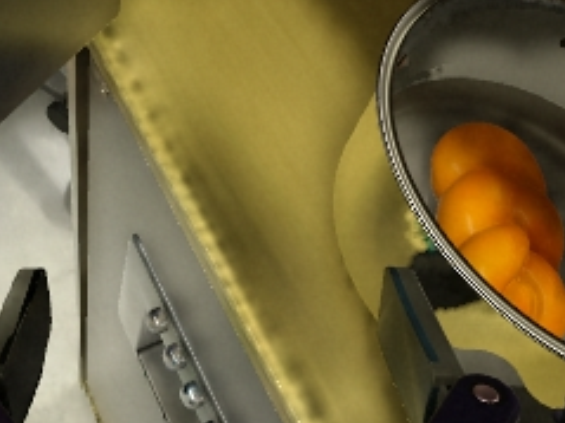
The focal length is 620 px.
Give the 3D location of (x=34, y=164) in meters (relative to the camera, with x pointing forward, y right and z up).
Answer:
(0.995, -0.414, 0.078)

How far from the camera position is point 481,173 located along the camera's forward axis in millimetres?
209

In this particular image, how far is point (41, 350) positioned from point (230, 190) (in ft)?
0.269

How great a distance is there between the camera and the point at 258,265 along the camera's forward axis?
198mm

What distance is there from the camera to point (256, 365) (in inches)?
7.55

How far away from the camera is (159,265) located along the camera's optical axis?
274mm

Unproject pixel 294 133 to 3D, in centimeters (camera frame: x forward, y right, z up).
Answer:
(22.5, 0.4, 2.8)

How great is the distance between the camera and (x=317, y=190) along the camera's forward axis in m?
0.216

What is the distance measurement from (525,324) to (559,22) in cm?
12.1

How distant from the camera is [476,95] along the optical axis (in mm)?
246

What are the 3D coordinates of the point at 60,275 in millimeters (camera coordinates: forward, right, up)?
(928, -340, -98)

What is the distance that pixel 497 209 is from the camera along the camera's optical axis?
20.2 centimetres

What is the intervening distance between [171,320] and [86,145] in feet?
0.363

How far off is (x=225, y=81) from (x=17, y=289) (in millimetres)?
115

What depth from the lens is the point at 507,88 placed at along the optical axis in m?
0.243

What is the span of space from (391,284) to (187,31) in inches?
5.12

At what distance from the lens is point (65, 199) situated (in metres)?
0.984
